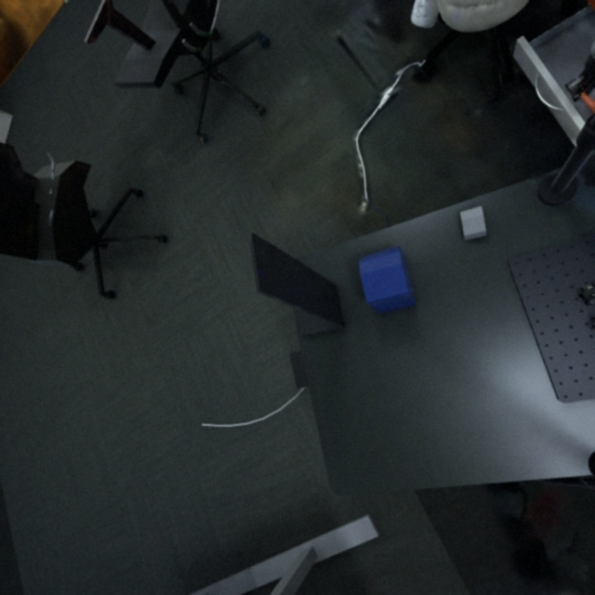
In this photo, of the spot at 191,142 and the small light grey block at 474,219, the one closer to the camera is the small light grey block at 474,219.
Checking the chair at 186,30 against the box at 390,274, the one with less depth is the box.
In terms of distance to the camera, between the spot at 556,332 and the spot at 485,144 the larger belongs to the spot at 485,144.
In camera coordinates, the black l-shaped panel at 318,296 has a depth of 0.764 m.
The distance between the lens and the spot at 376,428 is 0.836 m.
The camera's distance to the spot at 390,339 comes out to 0.846 m.
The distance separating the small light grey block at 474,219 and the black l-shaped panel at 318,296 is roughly 0.380 m.
